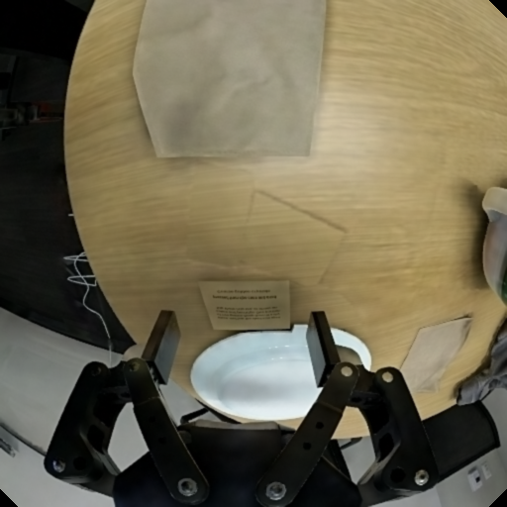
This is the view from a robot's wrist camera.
The brown napkin seen at (422, 355): how do the jaws need to move on all three axes to get there (cm)? Round it. Use a full sentence. The move that takes the tool tip to the brown napkin seen at (422, 355), in its own frame, is 20 cm right, 11 cm down and 2 cm forward.
How far is it from the fingertips to the small paper packet seen at (262, 308) (cm)? Round it. Use a full sentence. Distance from the claw tips to the small paper packet seen at (262, 308) is estimated at 3 cm.
How should the TCP move, along its own three axes, to reach the spot at (202, 122) (cm)? Round it. Use a full sentence. Reaching the spot at (202, 122) means the fingers travel 2 cm left, 11 cm up and 3 cm forward.
Right or left: which way to slide the gripper toward the spot at (220, 257)? Use a full sentence. Relative to the gripper, the spot at (220, 257) is on the left.
Lateral shift needed to align the end effector with the spot at (152, 113) (cm)? Round it. Use a full sentence. The left-right offset of the spot at (152, 113) with respect to the end effector is 5 cm left.
